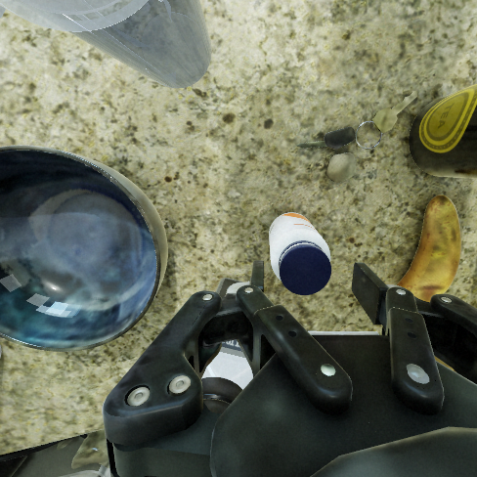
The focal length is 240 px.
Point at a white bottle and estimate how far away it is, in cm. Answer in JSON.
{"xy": [293, 233], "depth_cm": 19.5}
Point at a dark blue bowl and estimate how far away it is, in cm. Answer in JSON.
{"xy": [62, 222], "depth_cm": 26.1}
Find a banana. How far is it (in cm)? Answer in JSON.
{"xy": [442, 249], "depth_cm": 25.9}
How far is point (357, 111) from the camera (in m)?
0.259
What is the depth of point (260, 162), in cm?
26.5
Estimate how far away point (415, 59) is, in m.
0.251
